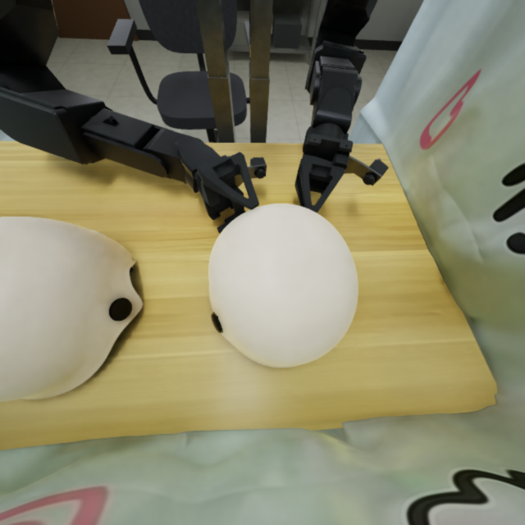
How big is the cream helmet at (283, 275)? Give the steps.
True size ≈ 20.0 cm
Edge pixels: (283, 203), (283, 367)
Apparent size = 367 - 203 = 164 px
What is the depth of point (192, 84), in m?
1.036
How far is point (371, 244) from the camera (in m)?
0.375
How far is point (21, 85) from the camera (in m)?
0.300
